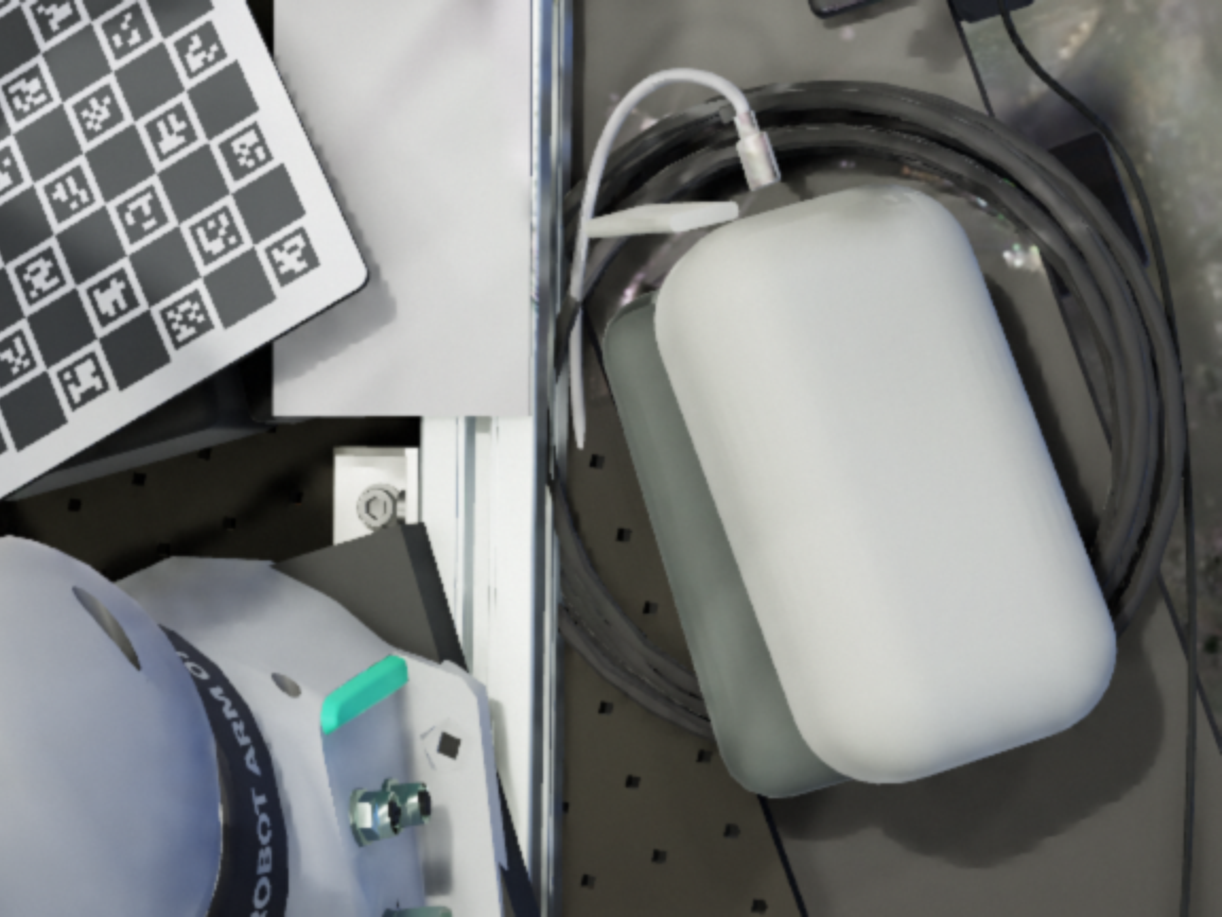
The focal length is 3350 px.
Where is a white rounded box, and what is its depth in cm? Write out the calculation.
Location: (845, 603)
Edge pixels: (773, 210), (941, 772)
Size in pixels = √((941 − 773)² + (772 − 210)²) = 587 px
Actual size ≈ 17.1 cm
Distance = focal length × actual size / size in pixels = 3350 × 17.1 / 587 = 97.6 cm
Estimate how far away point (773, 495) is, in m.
0.97
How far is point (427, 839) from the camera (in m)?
1.03
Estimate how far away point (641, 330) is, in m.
1.04
